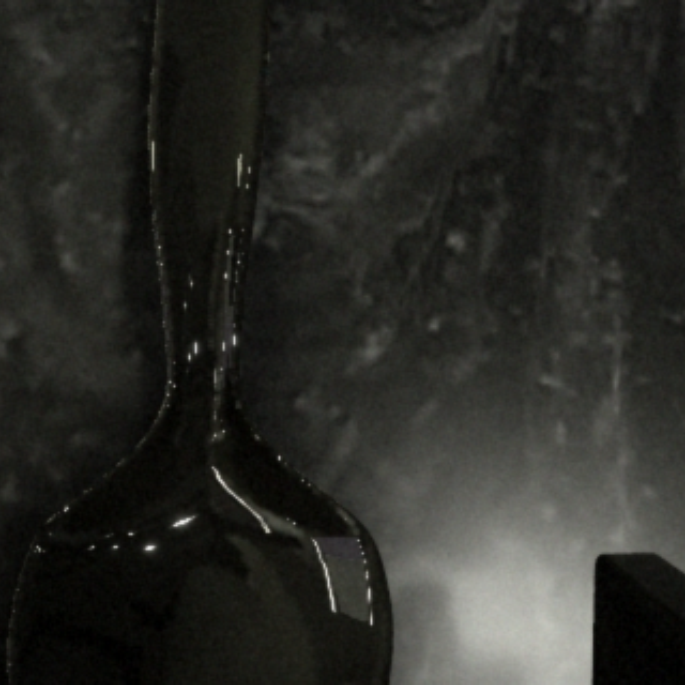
- Determine whether point (641, 497) is positioned to the right of the gripper in the frame.
A: No B: Yes
- B
- Please give the three-axis offset from the jaws to point (298, 123).
A: right: 0.007 meters, up: 0.075 meters and forward: 0.067 meters B: right: 0.007 meters, down: 0.075 meters and forward: 0.067 meters
- A
- How deep is point (641, 497) relative to the fingertips, in the gripper's pointing direction?
A: 0.019 meters B: 0.088 meters C: 0.041 meters
- C
- How should the TCP move, along its own three axes, to reach point (623, 13)?
A: left: 0.074 meters, down: 0.099 meters and forward: 0.077 meters B: right: 0.074 meters, down: 0.099 meters and forward: 0.077 meters C: left: 0.074 meters, up: 0.099 meters and forward: 0.077 meters D: right: 0.074 meters, up: 0.099 meters and forward: 0.077 meters
- D
